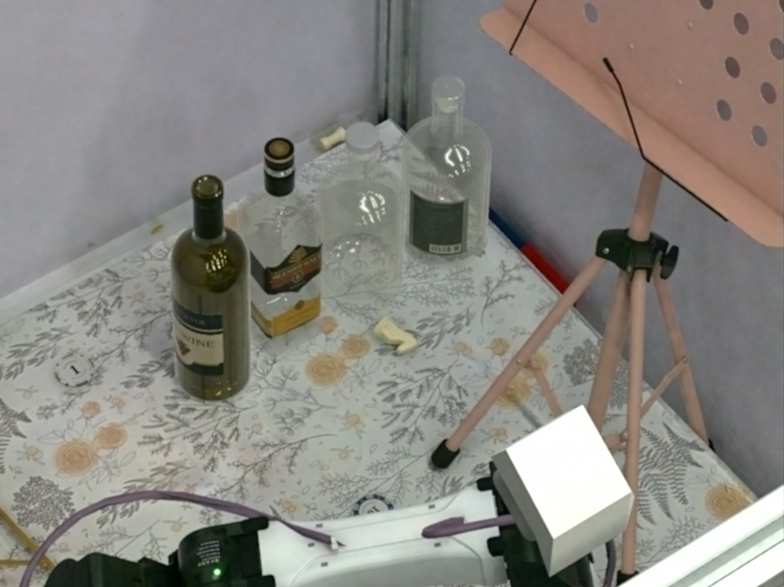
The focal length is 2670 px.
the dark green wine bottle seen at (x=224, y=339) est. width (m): 0.07
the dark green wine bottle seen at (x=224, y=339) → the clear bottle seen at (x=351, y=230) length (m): 0.16
